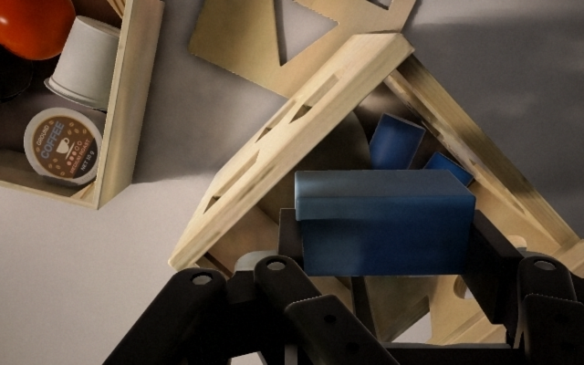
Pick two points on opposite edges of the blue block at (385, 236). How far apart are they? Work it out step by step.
True size ≈ 3.8 cm
Endpoints: (385, 169), (385, 275)
Size in pixels = 275 − 169 = 106 px
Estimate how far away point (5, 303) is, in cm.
38.1
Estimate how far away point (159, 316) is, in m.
0.10
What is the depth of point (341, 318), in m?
0.09
